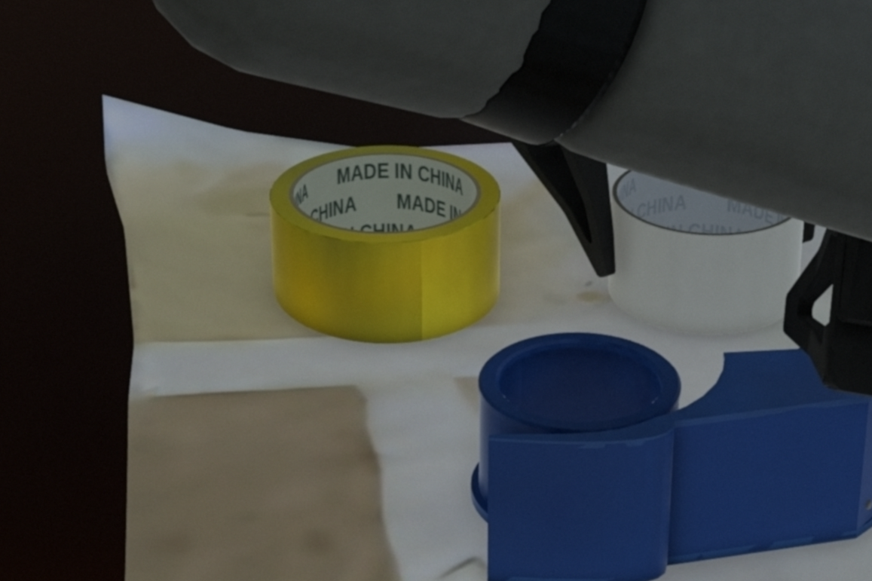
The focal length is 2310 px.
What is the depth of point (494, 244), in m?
0.957
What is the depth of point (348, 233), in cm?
92.8
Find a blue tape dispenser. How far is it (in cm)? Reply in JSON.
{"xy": [559, 433], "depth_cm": 79.1}
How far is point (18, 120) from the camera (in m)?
2.399
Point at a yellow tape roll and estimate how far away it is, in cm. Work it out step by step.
Position in the image: (356, 254)
Edge pixels: (271, 244), (499, 244)
Apparent size = 499 - 271 = 228 px
Physical size ~ 9.4 cm
Distance = focal length * physical size / apparent size = 2310 * 9.4 / 228 = 95.2 cm
